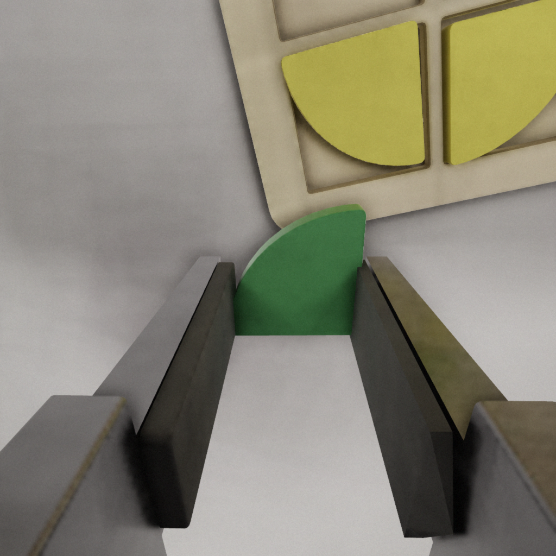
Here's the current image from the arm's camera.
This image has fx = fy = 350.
Input: If you measured straight from the spot at (x=23, y=300) to the yellow quarter circle tile at (x=344, y=75) with a ruler, what would you get?
[A] 14.8 in [B] 4.0 in [C] 28.3 in [D] 7.7 in
Output: B
Input: Which is nearest the camera out of the yellow quarter circle tile at (x=344, y=75) and the spot at (x=23, y=300)?
[A] the yellow quarter circle tile at (x=344, y=75) [B] the spot at (x=23, y=300)
Output: A
Input: How far away from the viewer does the green curved tile at (x=289, y=265) sit?
[A] 2.5 in [B] 6.7 in [C] 4.1 in
Output: A
Input: Is the spot at (x=551, y=176) less than 1.5 in away from where the picture was taken?
[A] Yes [B] No
Output: B
Input: Would you say the spot at (x=390, y=27) lies more than 2 in from where the camera is?
[A] No [B] Yes
Output: B
Input: What's the distance from my viewpoint to the spot at (x=195, y=549)?
[A] 2.9 in [B] 6.2 in
Output: B
Input: camera distance: the spot at (x=329, y=241) less than the spot at (x=60, y=411)?
[A] No [B] Yes
Output: A
